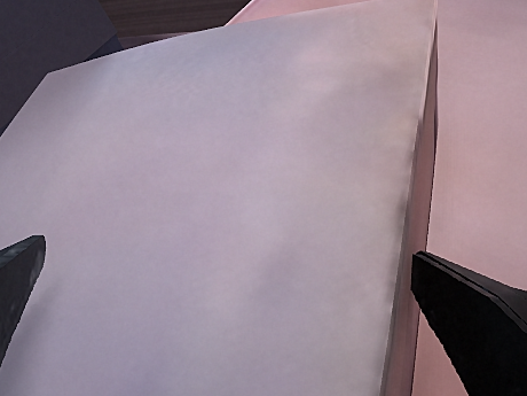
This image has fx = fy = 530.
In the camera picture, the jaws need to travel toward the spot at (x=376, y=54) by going up.
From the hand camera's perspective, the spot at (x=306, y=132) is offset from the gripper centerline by one inch up.
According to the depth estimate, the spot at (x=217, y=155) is six inches from the camera.
